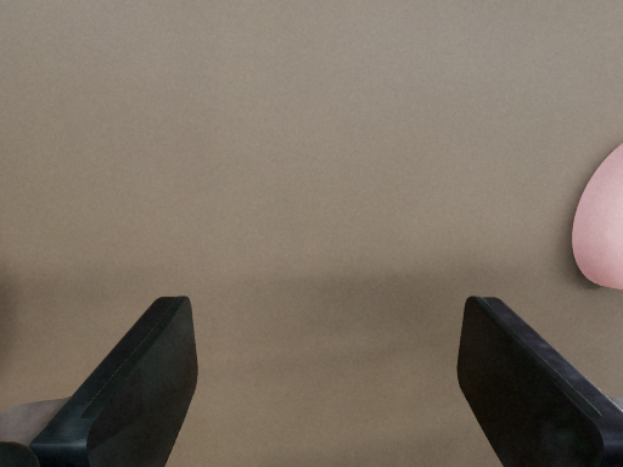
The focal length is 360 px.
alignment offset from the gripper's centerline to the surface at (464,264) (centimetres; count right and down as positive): (9.7, 4.4)
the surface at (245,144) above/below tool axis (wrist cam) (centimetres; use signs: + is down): -3.5
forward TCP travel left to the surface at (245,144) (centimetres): 11.4
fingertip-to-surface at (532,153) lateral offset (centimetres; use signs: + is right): 13.5
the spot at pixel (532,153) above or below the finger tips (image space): above
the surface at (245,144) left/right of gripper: left
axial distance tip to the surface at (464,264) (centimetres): 15.2
